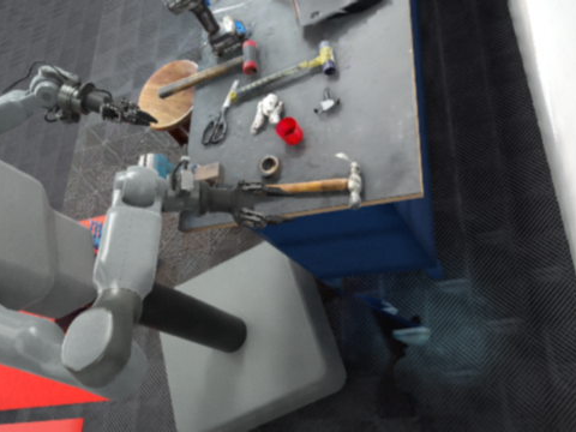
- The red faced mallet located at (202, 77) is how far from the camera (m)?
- Around 1.58 meters
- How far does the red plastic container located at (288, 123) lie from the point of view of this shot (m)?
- Around 1.39 meters
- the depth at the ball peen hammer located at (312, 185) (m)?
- Around 1.29 meters
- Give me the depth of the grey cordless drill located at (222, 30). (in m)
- Around 1.55 meters
